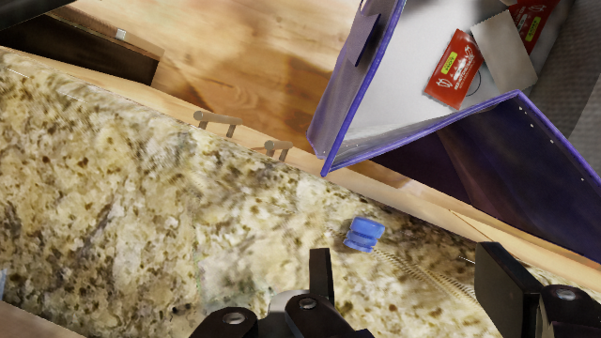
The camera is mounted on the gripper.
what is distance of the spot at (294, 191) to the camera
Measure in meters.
0.359
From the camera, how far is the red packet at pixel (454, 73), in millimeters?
518
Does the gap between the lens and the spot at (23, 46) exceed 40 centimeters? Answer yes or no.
yes
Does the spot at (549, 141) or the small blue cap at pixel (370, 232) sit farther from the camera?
small blue cap at pixel (370, 232)
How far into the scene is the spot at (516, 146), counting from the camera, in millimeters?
277
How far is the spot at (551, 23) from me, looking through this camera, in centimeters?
51.4
